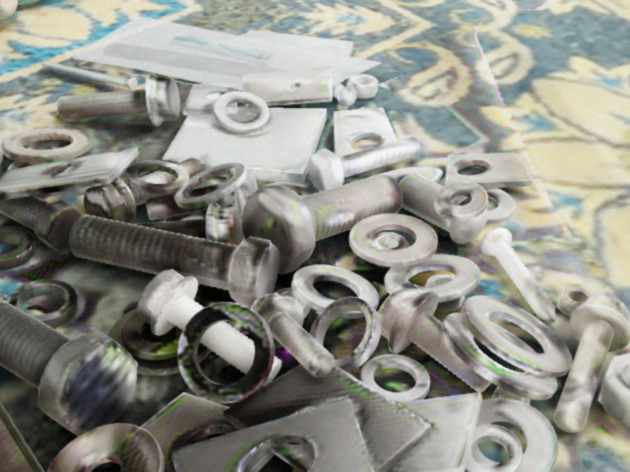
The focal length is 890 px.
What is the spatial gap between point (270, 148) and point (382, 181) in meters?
0.043

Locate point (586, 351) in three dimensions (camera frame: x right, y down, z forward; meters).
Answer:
(0.056, 0.024, 0.184)

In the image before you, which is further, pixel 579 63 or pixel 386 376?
pixel 579 63

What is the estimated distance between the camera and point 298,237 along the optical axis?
0.205 meters

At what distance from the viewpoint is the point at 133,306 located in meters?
0.203

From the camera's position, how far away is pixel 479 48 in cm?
34.1

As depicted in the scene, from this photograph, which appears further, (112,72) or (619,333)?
(112,72)

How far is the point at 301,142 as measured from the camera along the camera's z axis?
0.262 meters

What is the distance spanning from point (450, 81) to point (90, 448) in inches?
7.87

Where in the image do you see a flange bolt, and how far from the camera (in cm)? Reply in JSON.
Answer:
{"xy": [283, 308], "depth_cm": 18.9}

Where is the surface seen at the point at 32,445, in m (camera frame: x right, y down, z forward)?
(-0.053, 0.039, 0.168)

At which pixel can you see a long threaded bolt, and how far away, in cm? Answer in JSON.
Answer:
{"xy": [152, 255], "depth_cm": 20.5}

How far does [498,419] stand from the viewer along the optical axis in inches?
6.72

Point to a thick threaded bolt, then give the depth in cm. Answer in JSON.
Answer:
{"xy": [99, 394], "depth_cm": 16.6}

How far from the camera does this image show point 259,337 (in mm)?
175

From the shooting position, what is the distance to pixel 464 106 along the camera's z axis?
0.976 ft

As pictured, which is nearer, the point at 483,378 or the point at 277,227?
the point at 483,378

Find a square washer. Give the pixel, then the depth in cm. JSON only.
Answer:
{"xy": [346, 445], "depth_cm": 15.8}

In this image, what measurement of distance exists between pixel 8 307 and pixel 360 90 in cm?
15.1

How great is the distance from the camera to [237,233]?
21.6cm

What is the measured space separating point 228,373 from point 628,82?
0.205 metres
